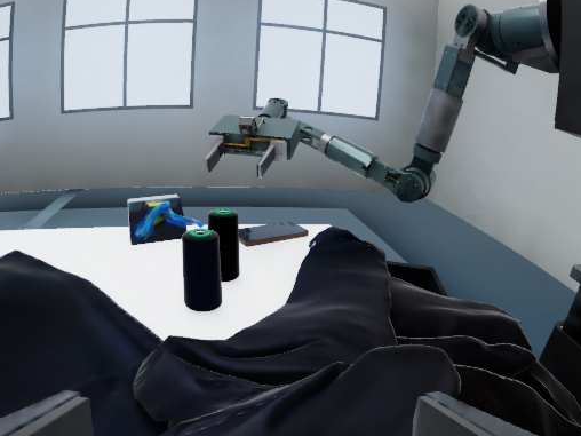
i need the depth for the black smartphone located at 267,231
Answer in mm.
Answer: 777 mm
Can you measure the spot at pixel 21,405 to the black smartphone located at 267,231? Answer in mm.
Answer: 585 mm
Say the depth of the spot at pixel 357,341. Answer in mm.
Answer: 332 mm
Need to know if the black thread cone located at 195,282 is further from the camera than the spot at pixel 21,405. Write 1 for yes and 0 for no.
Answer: 1
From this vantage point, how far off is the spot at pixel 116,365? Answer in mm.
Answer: 339 mm
